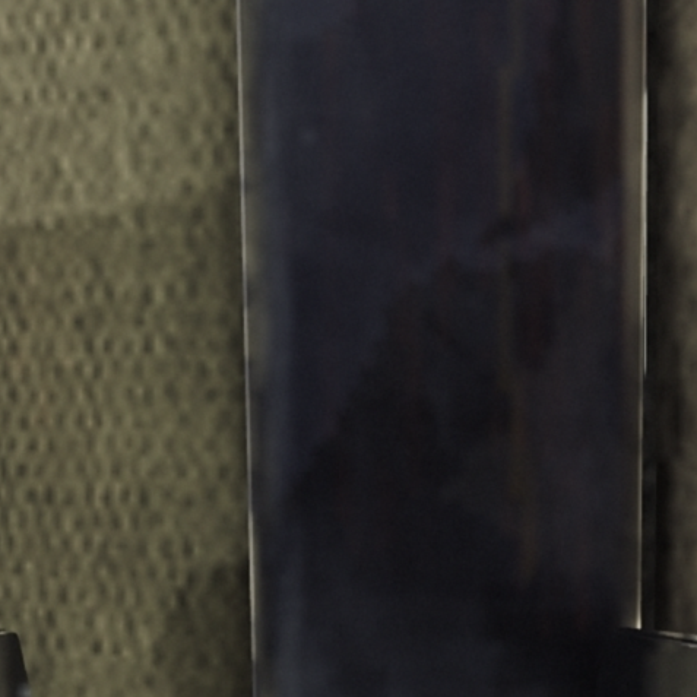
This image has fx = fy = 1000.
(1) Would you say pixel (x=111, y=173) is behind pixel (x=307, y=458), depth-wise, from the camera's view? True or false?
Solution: true
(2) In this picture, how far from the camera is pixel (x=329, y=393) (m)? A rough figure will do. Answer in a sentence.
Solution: The camera is 0.12 m from pixel (x=329, y=393).
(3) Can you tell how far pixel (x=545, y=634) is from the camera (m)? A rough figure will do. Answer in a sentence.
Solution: That's 0.12 m.
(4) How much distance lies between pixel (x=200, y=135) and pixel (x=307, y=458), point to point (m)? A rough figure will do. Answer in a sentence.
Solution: It comes to 0.05 m.
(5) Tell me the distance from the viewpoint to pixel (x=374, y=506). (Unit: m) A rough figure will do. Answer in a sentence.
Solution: I'd say 0.12 m.
